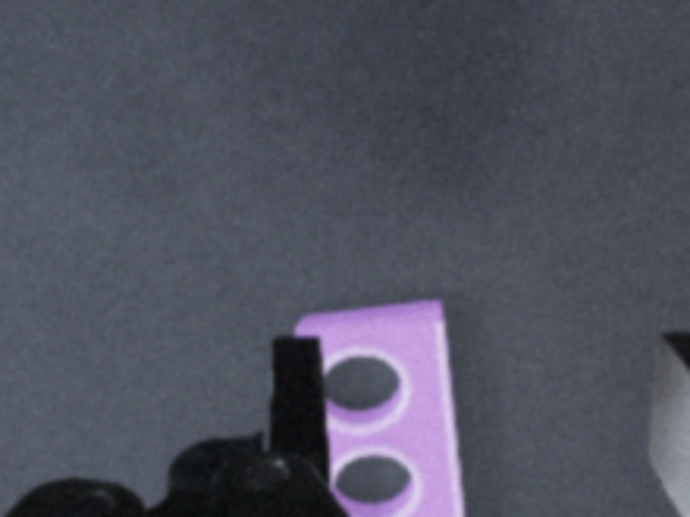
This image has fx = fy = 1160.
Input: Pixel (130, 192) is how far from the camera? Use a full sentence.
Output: Looking through the camera, pixel (130, 192) is about 21.8 centimeters away.
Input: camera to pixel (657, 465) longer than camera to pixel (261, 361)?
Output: no
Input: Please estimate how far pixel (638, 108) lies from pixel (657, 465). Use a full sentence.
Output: Pixel (638, 108) and pixel (657, 465) sit about 7.3 centimeters from each other.
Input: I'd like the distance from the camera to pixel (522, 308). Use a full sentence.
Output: The distance from the camera to pixel (522, 308) is 22.8 centimeters.
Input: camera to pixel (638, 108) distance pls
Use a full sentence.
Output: Pixel (638, 108) is at a depth of 21.6 centimeters.
